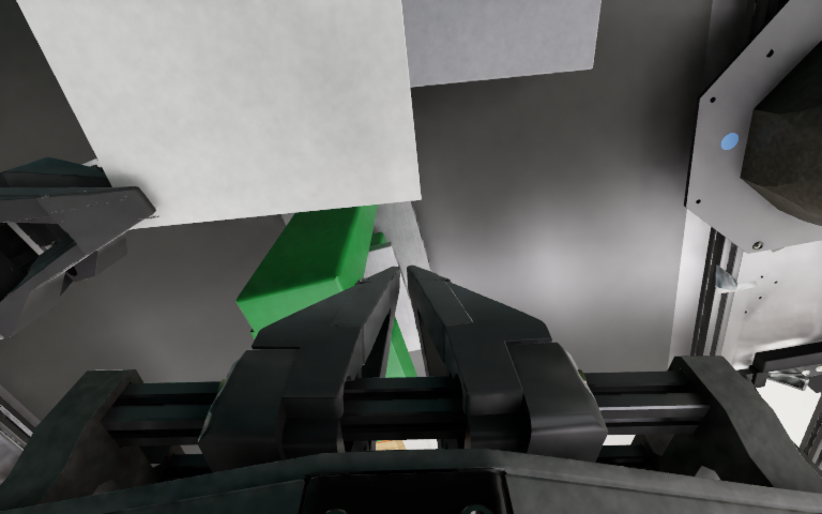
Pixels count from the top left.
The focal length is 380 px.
1. How far left/right must the TCP travel to sit in line with pixel (547, 104) in cm? Format: JSON Count right as positive.
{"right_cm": 11.7}
2. What is the projected distance from the fingertips to pixel (256, 148) along the approach direction in cm? Format: JSON
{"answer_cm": 1.7}
3. On which side, left or right, of the fingers is pixel (256, 148)? Format: JSON
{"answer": "left"}
4. L/R offset to pixel (276, 179) from the tips in cm? Format: JSON Count right as positive.
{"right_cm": -5.4}
5. how much further forward from fingertips to pixel (547, 104)
Answer in cm. Format: JSON
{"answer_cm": 19.3}
6. Work out how far pixel (276, 179) is from the camera's viewpoint. Answer in cm. Format: JSON
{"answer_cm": 15.8}
